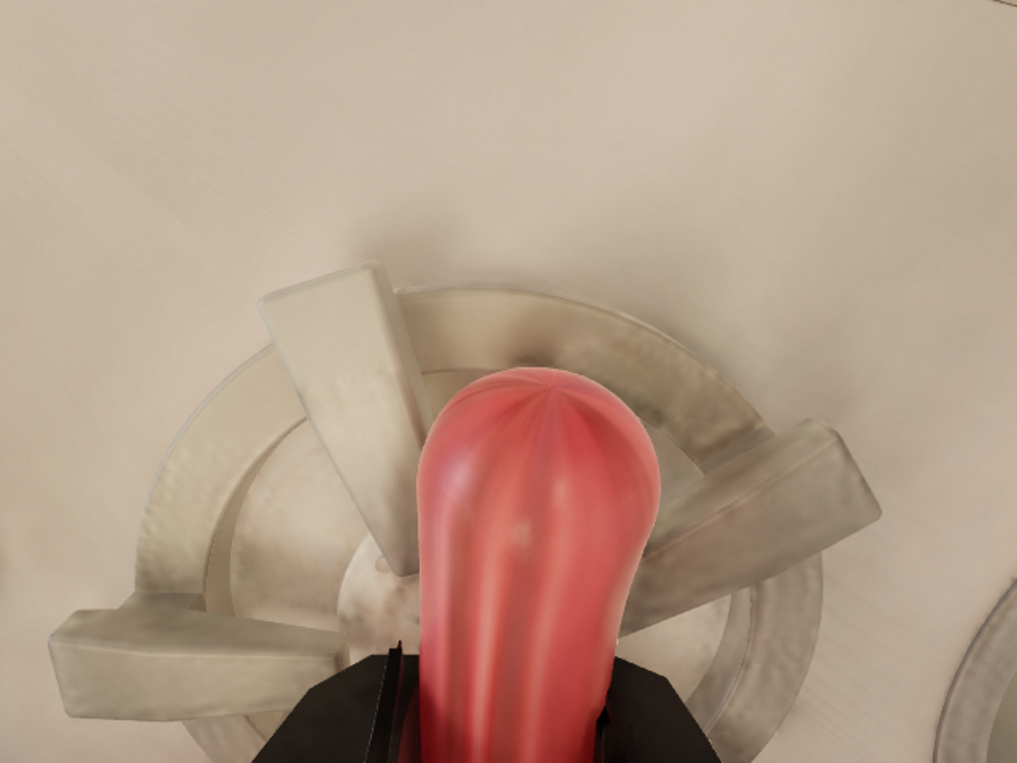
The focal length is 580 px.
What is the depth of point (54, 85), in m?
0.092
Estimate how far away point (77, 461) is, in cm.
11.1
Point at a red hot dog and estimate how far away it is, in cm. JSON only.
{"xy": [545, 561], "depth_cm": 5.5}
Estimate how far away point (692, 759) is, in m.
0.065
